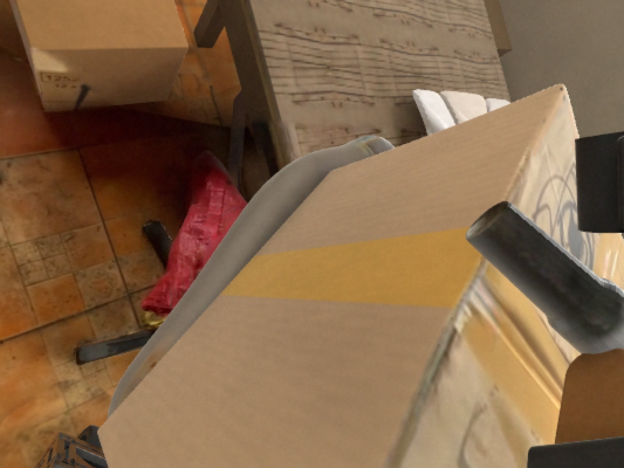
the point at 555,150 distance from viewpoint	20.8 cm
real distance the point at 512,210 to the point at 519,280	1.8 cm
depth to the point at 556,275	9.0 cm
